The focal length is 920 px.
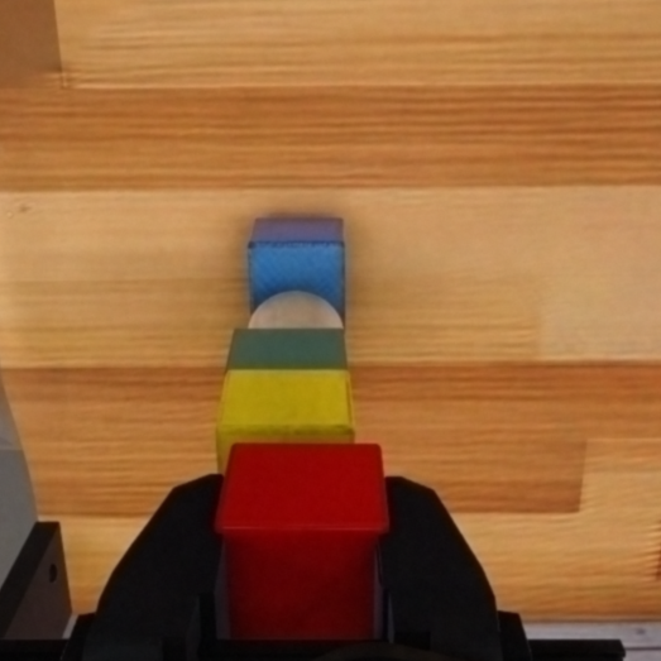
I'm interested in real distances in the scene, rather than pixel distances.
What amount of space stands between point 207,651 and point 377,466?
0.049 meters

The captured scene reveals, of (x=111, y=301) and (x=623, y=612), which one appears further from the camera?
(x=623, y=612)

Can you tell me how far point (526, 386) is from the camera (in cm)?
31.4

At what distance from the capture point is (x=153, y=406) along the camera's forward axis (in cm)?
31.7

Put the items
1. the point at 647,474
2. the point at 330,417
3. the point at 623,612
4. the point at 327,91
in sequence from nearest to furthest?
the point at 330,417
the point at 327,91
the point at 647,474
the point at 623,612

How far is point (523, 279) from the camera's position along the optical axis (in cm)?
30.0

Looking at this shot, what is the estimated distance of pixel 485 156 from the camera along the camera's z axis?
285 millimetres

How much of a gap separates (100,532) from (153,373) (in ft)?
0.225

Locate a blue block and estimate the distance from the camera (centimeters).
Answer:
(276, 247), 26.6 centimeters

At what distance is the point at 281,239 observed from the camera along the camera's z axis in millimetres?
268

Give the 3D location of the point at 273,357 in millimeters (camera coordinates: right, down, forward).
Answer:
(-14, 7, 224)

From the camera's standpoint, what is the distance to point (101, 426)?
1.048 ft

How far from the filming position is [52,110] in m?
0.280

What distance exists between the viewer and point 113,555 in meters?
0.339

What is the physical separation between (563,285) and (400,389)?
0.065 meters

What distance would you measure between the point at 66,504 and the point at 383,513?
8.07 inches

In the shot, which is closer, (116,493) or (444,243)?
(444,243)

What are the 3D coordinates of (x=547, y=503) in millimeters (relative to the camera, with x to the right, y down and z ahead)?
(79, 63, 331)
